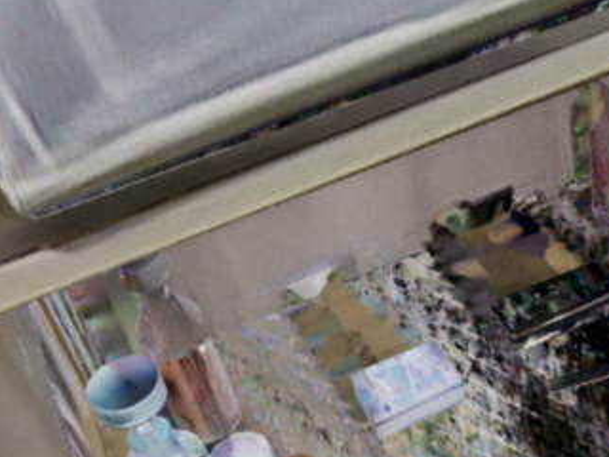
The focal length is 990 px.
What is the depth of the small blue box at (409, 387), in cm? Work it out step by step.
Physical span ~ 6.3 cm
Edge pixels: (363, 407), (452, 369)
Apparent span = sqrt((452 - 363)**2 + (407 - 369)**2) = 97 px
Distance from the camera = focal length * physical span / apparent span = 990 * 6.3 / 97 = 64.3 cm
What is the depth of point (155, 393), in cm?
50.4
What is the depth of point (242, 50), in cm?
32.1
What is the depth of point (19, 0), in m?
0.29
